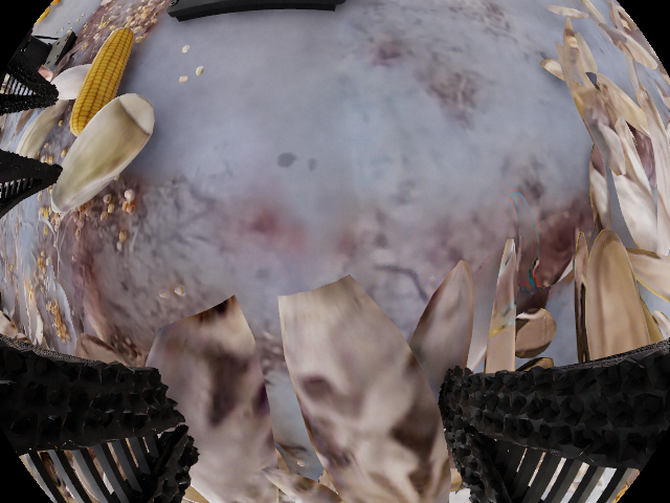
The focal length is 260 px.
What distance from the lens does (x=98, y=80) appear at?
0.144 metres

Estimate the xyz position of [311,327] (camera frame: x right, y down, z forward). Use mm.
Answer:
(-4, 14, 48)

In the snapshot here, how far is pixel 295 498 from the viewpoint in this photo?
61 millimetres

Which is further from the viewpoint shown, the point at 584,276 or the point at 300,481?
the point at 584,276

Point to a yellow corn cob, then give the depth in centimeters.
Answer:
(86, 106), 14.3 centimeters

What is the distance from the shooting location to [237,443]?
0.050 meters

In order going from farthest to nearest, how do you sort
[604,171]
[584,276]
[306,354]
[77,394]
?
[604,171]
[584,276]
[306,354]
[77,394]

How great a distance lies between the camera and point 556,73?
6.41 inches

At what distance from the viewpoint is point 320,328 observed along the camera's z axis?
0.047 metres

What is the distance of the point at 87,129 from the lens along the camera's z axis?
0.415ft

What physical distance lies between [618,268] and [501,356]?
4.33 inches

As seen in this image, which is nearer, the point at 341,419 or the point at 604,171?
the point at 341,419

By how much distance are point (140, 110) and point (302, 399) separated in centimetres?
22.5

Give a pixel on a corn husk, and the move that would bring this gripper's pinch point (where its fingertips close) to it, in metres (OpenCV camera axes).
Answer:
(79, 180), offset (-0.217, -0.102, 0.077)

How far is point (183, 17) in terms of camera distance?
169 mm

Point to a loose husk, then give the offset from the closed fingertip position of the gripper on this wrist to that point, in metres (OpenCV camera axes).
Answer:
[352, 407], offset (0.006, -0.007, -0.011)

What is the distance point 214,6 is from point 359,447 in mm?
343

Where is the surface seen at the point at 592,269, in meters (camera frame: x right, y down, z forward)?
(0.181, 0.013, 0.119)

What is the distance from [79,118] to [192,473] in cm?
30.4

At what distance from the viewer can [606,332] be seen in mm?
86
